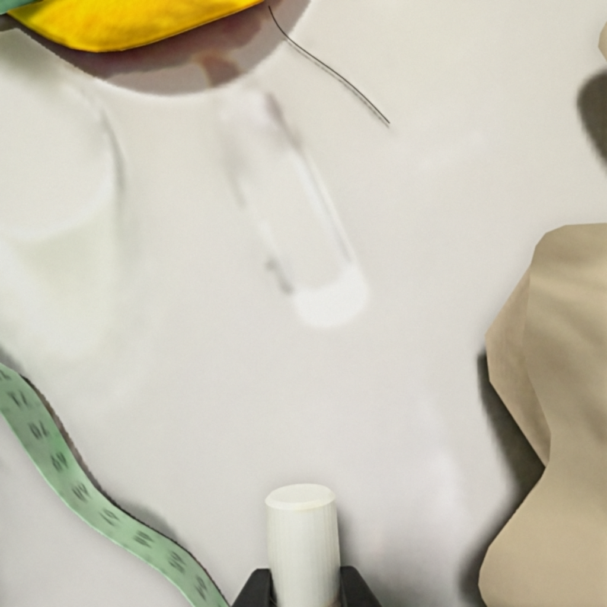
I want to know how far the green tape measure at x=26, y=410 is from the camera. -> I'd say 0.122 m.
depth from camera for the spot at pixel x=545, y=541 -> That's 0.101 m.
Depth of the spot at pixel x=284, y=605 from the viewer? -> I'd estimate 0.090 m.
From where this photo was taken, how far away is the spot at pixel x=292, y=485? -> I'd estimate 0.103 m.
Is the spot at pixel x=580, y=302 at less than 0.05 m from the camera? Reply YES or NO. -> NO
What distance separates the green tape measure at x=26, y=410 from the spot at pixel x=292, y=485? -> ~0.073 m
